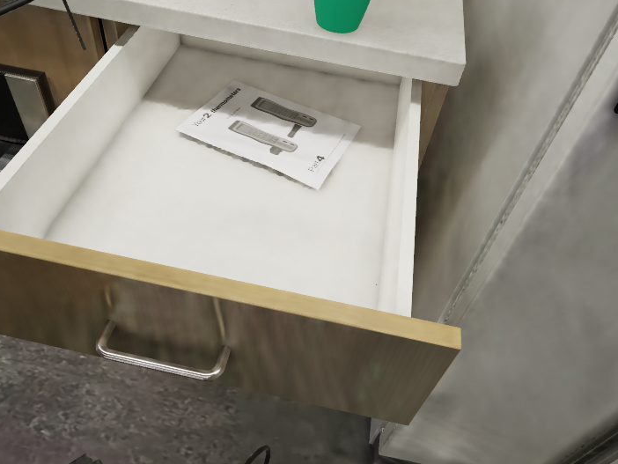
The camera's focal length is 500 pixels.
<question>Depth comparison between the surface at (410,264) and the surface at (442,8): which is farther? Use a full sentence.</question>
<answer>From the camera's viewpoint, the farther of the surface at (410,264) and the surface at (442,8) is the surface at (442,8).</answer>
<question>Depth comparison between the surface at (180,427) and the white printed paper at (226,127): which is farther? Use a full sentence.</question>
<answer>From the camera's viewpoint, the farther of the surface at (180,427) and the white printed paper at (226,127) is the surface at (180,427).</answer>
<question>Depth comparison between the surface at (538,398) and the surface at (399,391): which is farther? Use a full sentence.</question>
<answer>From the camera's viewpoint, the farther of the surface at (538,398) and the surface at (399,391) is the surface at (538,398).</answer>
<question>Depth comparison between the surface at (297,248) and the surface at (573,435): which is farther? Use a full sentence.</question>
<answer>From the camera's viewpoint, the farther of the surface at (297,248) and the surface at (573,435) is the surface at (573,435).</answer>
